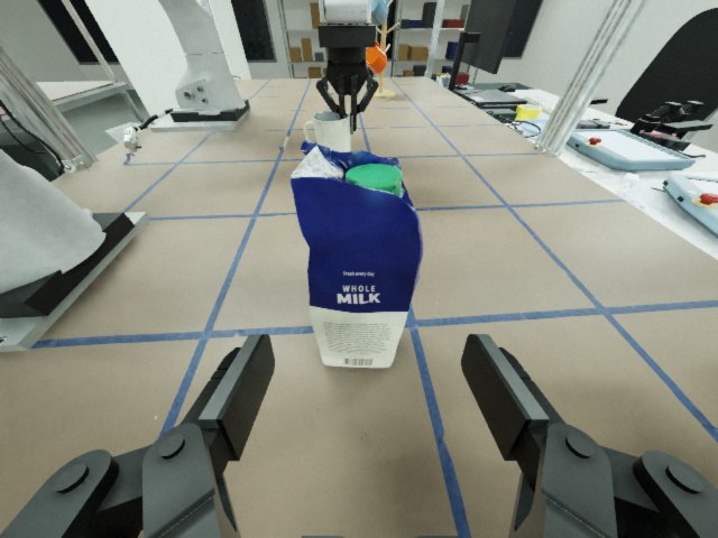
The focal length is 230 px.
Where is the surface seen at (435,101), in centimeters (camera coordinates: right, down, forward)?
(33.5, -73.1, 101.5)

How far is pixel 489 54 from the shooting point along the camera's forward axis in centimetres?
111.9

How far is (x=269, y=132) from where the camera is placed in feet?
2.431

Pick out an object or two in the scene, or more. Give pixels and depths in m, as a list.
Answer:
- teach pendant (647, 158): 0.699 m

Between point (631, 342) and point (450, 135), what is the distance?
26.77 inches

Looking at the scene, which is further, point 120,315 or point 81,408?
point 120,315

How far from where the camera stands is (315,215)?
0.382 ft

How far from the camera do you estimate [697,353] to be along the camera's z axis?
25.1cm

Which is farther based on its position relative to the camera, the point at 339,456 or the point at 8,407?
the point at 8,407

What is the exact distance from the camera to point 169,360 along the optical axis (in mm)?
248

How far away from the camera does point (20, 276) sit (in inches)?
10.22

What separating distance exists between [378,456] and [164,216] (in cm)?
50.8

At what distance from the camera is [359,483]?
0.182m

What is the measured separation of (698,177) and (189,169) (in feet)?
4.249

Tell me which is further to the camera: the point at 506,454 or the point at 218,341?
the point at 218,341

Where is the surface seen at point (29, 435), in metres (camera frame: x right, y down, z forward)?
(-0.287, 0.145, 0.203)

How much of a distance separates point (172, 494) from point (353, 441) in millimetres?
184

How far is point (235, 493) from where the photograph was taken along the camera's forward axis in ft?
0.584
